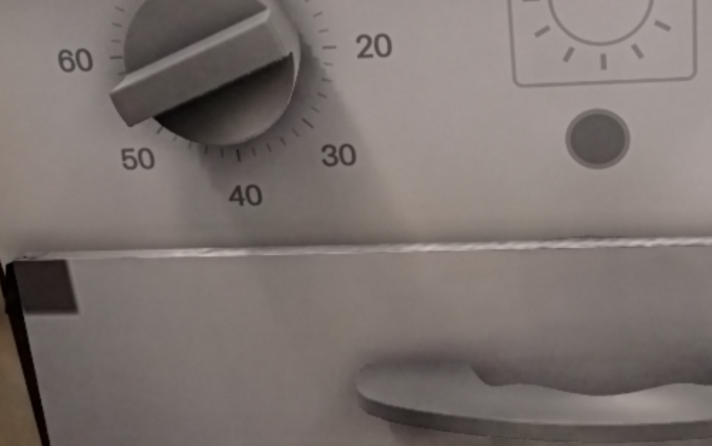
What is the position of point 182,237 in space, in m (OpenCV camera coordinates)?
(-0.046, 0.004, 0.306)

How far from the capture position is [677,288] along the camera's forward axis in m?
0.280

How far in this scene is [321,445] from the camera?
1.055 ft

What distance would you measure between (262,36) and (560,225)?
0.294ft

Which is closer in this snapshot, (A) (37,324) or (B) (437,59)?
(B) (437,59)

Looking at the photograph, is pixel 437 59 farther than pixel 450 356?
No

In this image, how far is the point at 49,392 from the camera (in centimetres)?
33.2

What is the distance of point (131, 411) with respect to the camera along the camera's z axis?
32.9 cm

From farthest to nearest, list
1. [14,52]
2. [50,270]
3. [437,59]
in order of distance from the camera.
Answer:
[50,270] → [14,52] → [437,59]

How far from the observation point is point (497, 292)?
11.43 inches

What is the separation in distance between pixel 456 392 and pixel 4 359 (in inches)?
5.29

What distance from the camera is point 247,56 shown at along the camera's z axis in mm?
255

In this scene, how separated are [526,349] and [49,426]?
141mm

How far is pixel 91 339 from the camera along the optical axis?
32.1 cm

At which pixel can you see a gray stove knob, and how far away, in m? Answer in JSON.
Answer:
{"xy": [221, 86], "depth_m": 0.269}

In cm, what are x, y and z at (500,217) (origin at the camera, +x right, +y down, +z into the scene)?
(3.7, -0.1, 28.6)

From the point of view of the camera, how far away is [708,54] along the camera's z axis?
25.7cm

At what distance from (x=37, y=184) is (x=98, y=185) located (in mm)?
17
